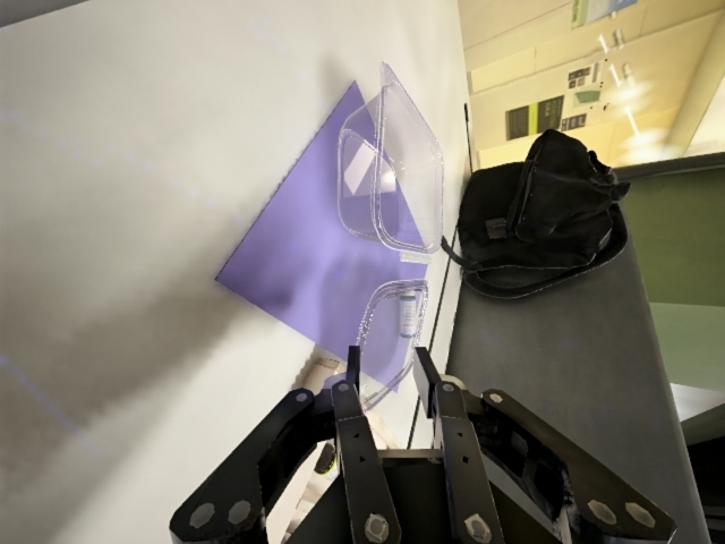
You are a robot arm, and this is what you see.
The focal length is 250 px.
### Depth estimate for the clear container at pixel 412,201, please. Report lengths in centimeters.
It's about 36.2 cm away.

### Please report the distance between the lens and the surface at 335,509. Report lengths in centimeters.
7.3 cm.

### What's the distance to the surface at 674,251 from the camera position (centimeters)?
Roughly 130.9 cm.

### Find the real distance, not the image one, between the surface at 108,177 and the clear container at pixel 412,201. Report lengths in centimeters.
Roughly 31.7 cm in a straight line.

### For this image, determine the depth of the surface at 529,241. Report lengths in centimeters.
I'd say 61.4 cm.

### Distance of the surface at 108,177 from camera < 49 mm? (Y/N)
N

